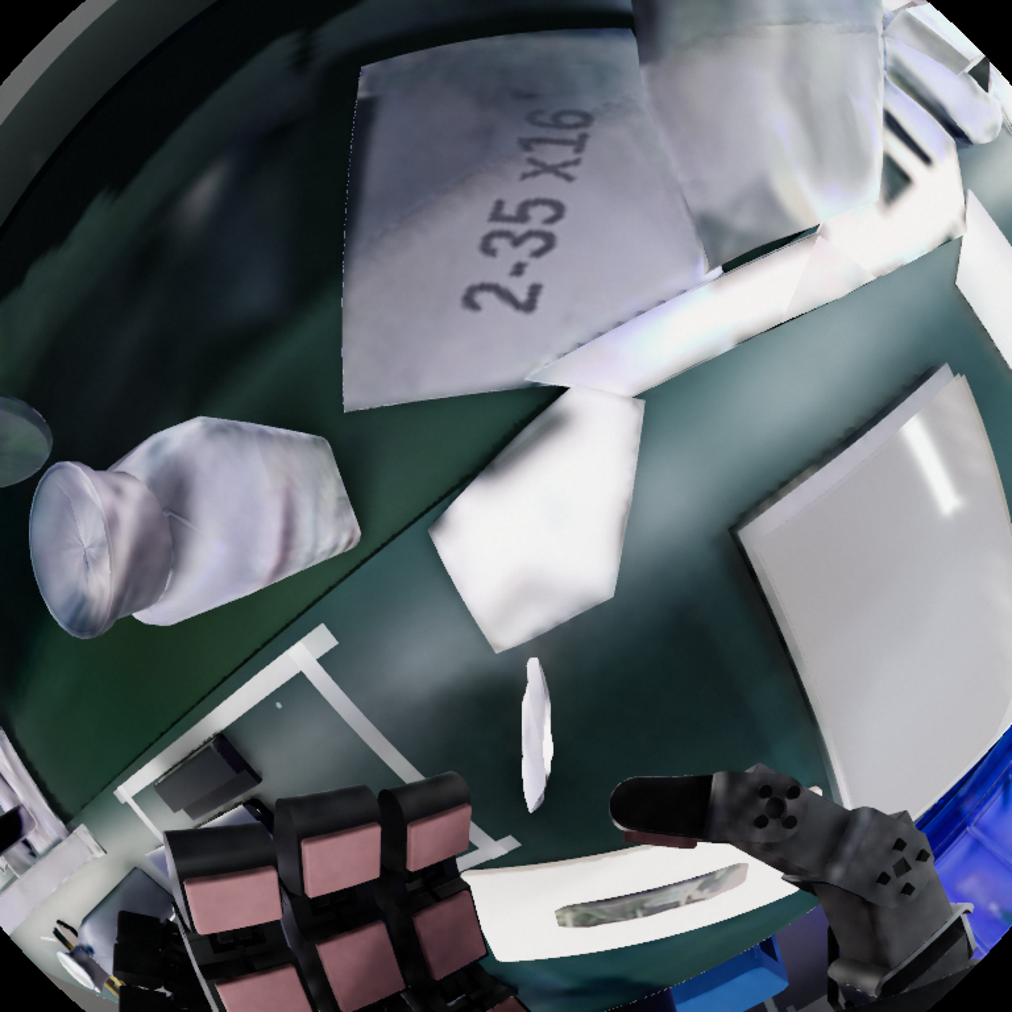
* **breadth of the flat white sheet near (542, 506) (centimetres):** 8.8
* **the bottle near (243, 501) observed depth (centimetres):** 10.5
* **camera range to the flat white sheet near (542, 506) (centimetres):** 16.1
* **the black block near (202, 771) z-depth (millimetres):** 172
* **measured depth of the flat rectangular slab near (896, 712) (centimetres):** 14.8
